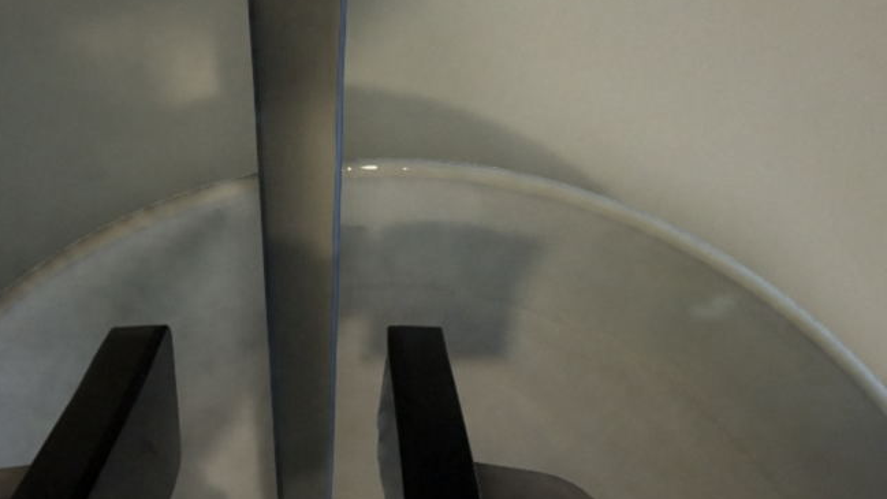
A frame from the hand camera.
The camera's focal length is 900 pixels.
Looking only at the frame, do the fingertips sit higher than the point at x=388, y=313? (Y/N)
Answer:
N
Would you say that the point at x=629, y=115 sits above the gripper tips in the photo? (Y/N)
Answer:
Y
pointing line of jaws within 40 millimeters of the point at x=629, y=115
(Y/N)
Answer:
N
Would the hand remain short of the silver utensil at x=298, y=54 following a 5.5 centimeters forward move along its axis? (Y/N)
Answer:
N
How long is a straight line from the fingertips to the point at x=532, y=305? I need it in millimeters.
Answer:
60 millimeters
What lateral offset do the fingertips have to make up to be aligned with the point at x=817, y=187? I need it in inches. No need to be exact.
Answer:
right: 4 inches
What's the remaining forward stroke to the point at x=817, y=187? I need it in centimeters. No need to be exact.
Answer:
8 centimeters
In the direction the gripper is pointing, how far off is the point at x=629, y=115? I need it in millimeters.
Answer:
83 millimeters
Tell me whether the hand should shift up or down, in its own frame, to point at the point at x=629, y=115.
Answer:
up
